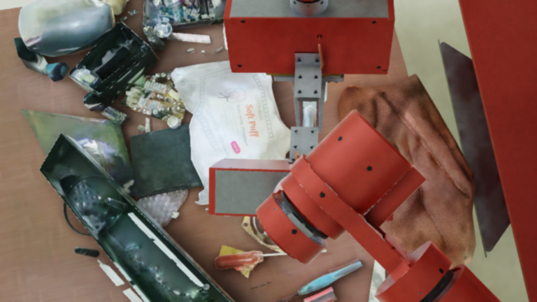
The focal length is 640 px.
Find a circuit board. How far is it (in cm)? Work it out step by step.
Pixel: (159, 100)
Edges: (149, 115), (169, 71)
Apparent size = sqrt((169 - 149)^2 + (115 - 71)^2) = 48 px
Physical size ≈ 7.2 cm
Depth = focal length * physical size / apparent size = 640 * 7.2 / 48 = 96.0 cm
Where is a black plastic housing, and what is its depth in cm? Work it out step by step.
Pixel: (131, 226)
Edges: (108, 256), (149, 215)
Apparent size = sqrt((149 - 108)^2 + (256 - 215)^2) = 58 px
Physical size ≈ 7.4 cm
Depth = focal length * physical size / apparent size = 640 * 7.4 / 58 = 81.7 cm
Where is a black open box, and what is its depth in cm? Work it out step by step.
Pixel: (99, 68)
Edges: (88, 91), (141, 38)
Apparent size = sqrt((141 - 88)^2 + (91 - 38)^2) = 75 px
Physical size ≈ 10.6 cm
Depth = focal length * physical size / apparent size = 640 * 10.6 / 75 = 90.5 cm
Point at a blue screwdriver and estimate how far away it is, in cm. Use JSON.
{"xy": [320, 282], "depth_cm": 81.9}
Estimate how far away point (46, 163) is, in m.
0.861
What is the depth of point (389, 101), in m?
0.879
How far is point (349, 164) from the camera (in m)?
0.395
